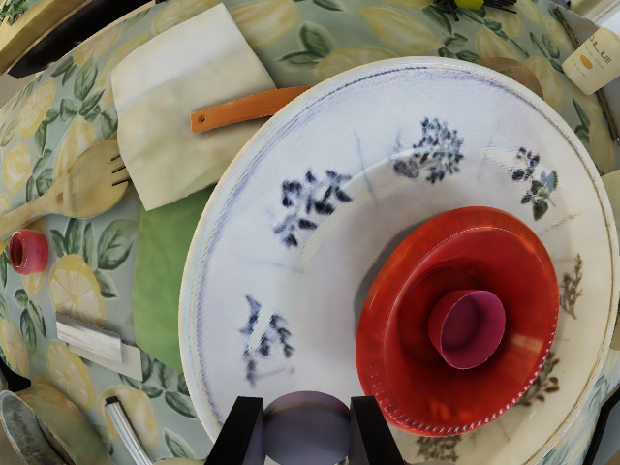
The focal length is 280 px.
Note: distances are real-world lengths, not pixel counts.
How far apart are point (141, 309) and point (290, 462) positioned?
0.178 metres

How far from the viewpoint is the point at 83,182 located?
0.186 m

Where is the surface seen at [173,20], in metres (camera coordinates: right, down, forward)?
(-0.139, -0.217, 0.200)

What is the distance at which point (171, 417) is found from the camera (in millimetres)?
183

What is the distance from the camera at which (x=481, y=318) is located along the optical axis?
17.4 cm

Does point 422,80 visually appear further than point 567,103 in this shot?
No

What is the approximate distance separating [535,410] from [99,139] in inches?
18.27

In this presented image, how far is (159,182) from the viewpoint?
176 millimetres

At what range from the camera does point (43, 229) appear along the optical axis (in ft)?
0.618

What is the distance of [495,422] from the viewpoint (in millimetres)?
163

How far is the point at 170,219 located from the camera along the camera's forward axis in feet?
0.622

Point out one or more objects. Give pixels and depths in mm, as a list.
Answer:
- orange handled utensil [215,116]: 185 mm
- wooden spatula [97,178]: 186 mm

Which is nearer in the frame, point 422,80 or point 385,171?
point 422,80

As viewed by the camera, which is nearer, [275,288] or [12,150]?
[275,288]

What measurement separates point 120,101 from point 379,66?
8.84 inches

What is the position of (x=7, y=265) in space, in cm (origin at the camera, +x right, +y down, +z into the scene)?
(-36.1, 4.0, 18.4)

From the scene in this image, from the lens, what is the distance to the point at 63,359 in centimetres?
18.2

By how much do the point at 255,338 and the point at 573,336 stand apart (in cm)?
26.9
